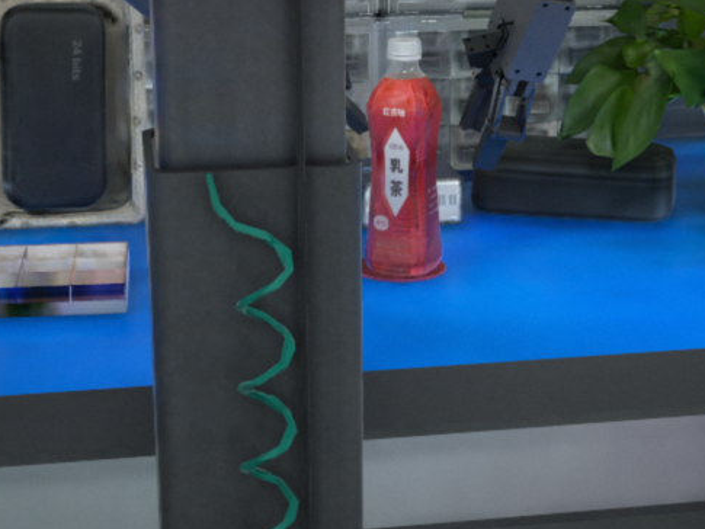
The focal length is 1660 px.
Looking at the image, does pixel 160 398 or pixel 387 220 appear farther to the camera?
pixel 387 220

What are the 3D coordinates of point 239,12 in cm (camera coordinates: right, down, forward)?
(-7.1, -15.8, 104.2)

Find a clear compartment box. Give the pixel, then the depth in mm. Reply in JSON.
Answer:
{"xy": [9, 294], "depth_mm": 1437}

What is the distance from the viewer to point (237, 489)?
1.126 metres

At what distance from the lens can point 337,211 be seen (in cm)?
108.0

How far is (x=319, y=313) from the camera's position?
109.8cm

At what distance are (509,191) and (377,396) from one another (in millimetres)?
475

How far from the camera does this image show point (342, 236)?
1.085 m

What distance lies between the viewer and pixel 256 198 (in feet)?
3.508

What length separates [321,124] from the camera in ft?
3.513

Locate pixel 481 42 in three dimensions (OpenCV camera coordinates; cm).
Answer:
(12.8, -21.9, 164.0)

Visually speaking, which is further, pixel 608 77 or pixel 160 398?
pixel 608 77

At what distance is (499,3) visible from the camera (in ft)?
5.424

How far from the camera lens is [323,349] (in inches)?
43.54

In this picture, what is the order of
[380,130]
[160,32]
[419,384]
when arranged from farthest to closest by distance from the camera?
[380,130] > [419,384] > [160,32]

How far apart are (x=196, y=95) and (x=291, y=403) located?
0.217 meters

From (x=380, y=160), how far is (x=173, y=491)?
49.5 cm

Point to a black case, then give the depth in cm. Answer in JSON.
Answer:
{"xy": [57, 173], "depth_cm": 171.0}

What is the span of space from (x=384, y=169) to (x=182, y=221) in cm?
48.2
